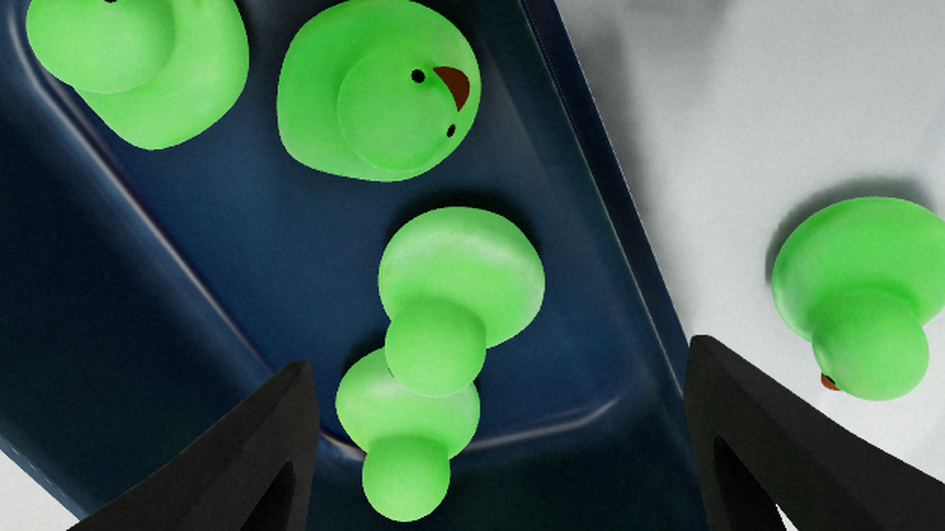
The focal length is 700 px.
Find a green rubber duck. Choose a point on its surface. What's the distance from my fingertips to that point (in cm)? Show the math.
Where the fingertips would meet: at (499, 378), depth ≈ 11.2 cm
Green rubber duck: at (853, 251), depth ≈ 18.5 cm
Forward = object depth − fingertip depth = 18.5 − 11.2 = 7.3 cm
Right of the fingertips ≈ 9.6 cm
Down from the fingertips ≈ -1.2 cm
Total distance = √(forward² + right² + down²) = √(7.3² + 9.6² + (-1.2)²) = 12.1 cm
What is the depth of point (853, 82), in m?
0.181
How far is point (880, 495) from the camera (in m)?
0.063
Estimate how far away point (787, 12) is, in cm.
17.4
